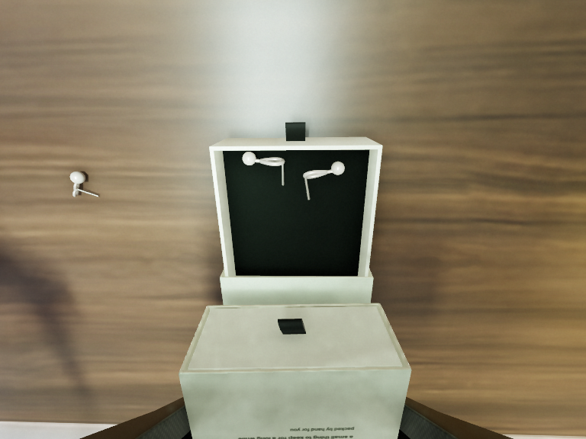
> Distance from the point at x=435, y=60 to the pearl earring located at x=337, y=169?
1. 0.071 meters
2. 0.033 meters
1.
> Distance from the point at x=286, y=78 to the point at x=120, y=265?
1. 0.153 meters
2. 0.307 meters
1.
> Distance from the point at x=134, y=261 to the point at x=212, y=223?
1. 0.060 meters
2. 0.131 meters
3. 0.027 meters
1.
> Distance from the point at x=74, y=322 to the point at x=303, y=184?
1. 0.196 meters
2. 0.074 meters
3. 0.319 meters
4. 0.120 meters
1.
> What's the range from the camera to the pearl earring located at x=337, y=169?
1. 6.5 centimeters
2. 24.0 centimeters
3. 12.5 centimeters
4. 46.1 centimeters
3.
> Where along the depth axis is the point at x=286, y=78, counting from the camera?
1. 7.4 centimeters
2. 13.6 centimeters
2.
